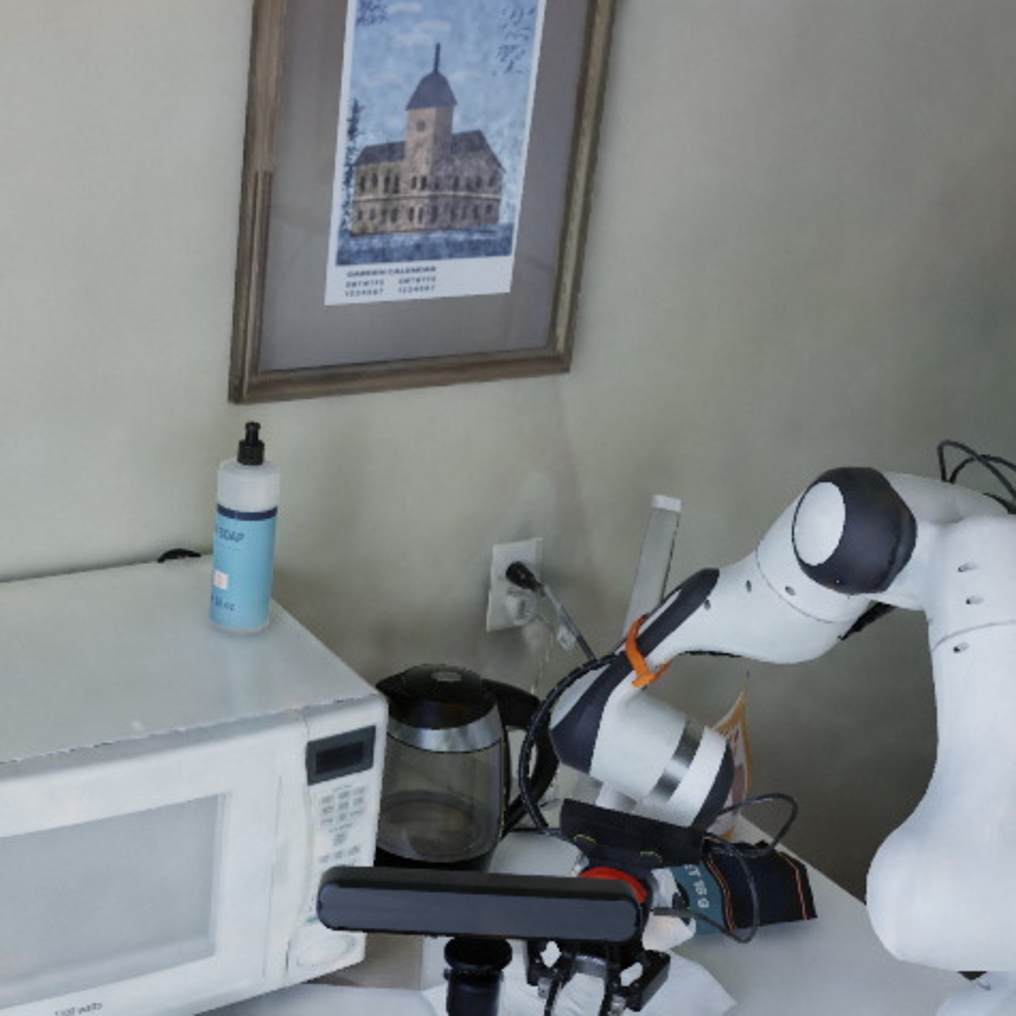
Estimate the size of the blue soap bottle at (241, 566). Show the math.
Physical span ~ 17.6 cm
Endpoints: (237, 633), (249, 465)
Span in the image = sqrt((249 - 237)**2 + (633 - 465)**2) = 168 px
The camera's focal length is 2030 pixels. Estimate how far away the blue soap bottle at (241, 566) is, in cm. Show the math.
Distance = focal length * physical span / span in the image = 2030 * 17.6 / 168 = 212.7 cm
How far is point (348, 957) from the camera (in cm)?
203.9
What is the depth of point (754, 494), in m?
2.715
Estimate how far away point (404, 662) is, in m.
2.473
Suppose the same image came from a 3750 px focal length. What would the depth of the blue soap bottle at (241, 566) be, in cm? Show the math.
Distance = focal length * physical span / span in the image = 3750 * 17.6 / 168 = 392.9 cm
